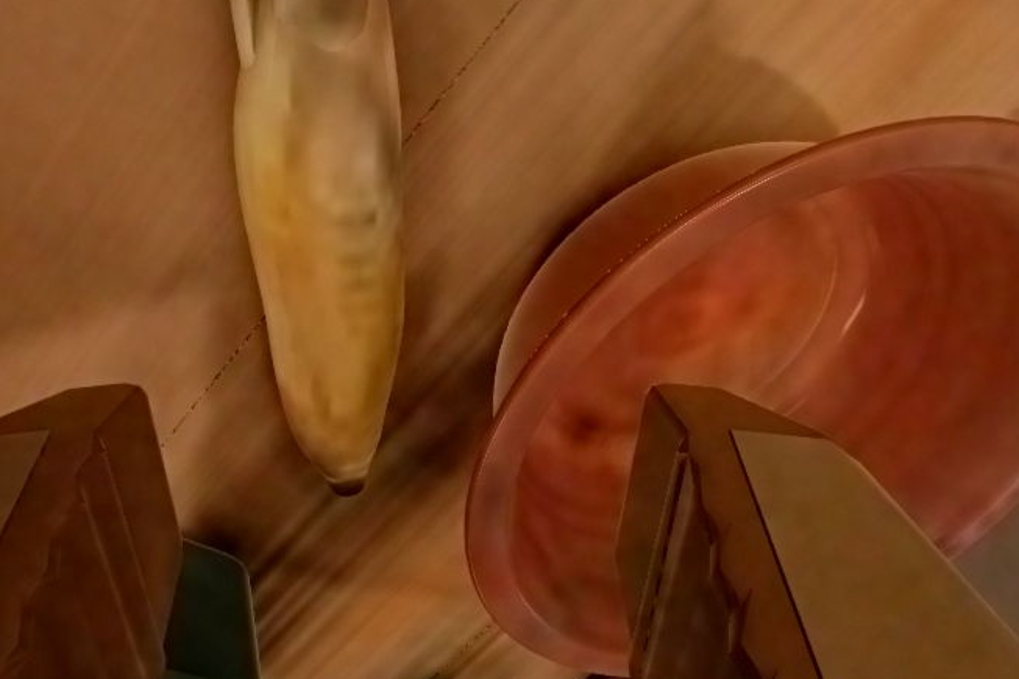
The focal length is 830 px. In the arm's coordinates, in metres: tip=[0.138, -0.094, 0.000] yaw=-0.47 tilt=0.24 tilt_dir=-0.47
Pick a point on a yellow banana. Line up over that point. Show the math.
Yellow banana: at (325, 100)
Where the gripper would land: (296, 140)
Error right in the picture ≈ 0.007 m
Error up in the picture ≈ 0.007 m
Picture right, in the arm's axes = (cos(yaw), sin(yaw)) = (cos(-0.47), sin(-0.47)) = (0.892, -0.453)
Picture up, in the arm's axes = (-sin(yaw), cos(yaw)) = (0.453, 0.892)
Move = error right · picture right + error up · picture up = 0.007 · (0.892, -0.453) + 0.007 · (0.453, 0.892) = (0.009, 0.003) m
Target = tip + move = (0.138, -0.094) + (0.009, 0.003) = (0.147, -0.091) m
Distance to move = √(0.009² + 0.003²) = 0.009 m
Lined up before the move (within 0.02 m)? 0.009 < 0.02, so yes
